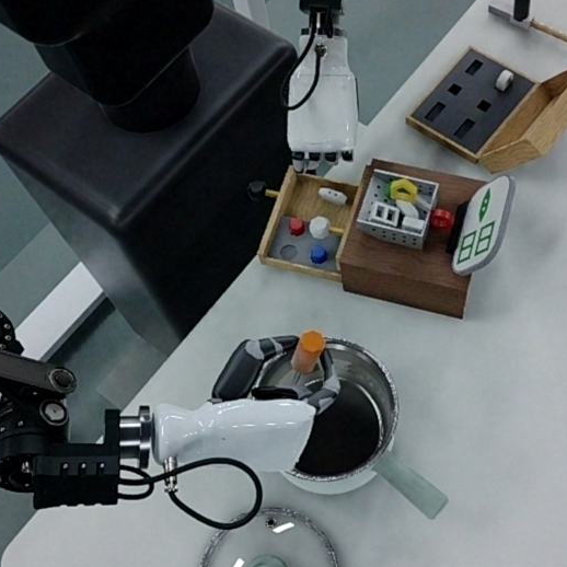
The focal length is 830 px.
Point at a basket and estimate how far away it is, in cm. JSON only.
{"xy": [425, 197], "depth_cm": 98.4}
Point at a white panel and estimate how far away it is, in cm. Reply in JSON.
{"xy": [497, 206], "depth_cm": 90.6}
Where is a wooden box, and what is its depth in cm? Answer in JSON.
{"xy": [498, 125], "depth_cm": 111.2}
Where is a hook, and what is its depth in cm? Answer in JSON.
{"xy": [314, 339], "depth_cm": 72.5}
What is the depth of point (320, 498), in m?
0.94
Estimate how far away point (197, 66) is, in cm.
122.3
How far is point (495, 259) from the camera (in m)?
1.05
